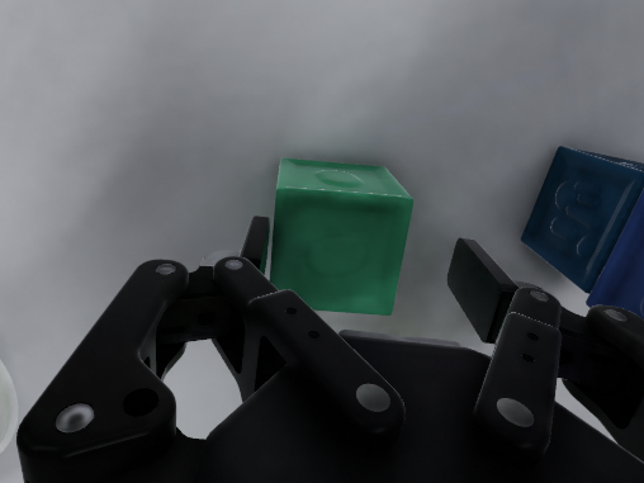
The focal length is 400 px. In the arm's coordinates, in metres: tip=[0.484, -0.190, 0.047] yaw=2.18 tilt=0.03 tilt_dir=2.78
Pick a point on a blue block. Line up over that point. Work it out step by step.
Blue block: at (577, 233)
Spot straight below the gripper: (344, 202)
Gap right in the image ≈ 0.101 m
Gap up in the image ≈ 0.008 m (measured in the arm's xy plane; from this camera angle, the point appears below the landing spot)
Image right, in the arm's axes = (cos(yaw), sin(yaw)) = (cos(2.18), sin(2.18)) = (-0.572, 0.820)
Image up, in the arm's axes = (-sin(yaw), cos(yaw)) = (-0.820, -0.572)
Move = gap right × image right + gap up × image up = 0.101 × (-0.572, 0.820) + 0.008 × (-0.820, -0.572) = (-0.064, 0.078) m
Target = tip + move = (0.484, -0.190) + (-0.064, 0.078) = (0.420, -0.112) m
Distance to move = √((-0.064)² + 0.078²) = 0.101 m
Already lined up (within 0.02 m)? 0.101 ≥ 0.02, so no
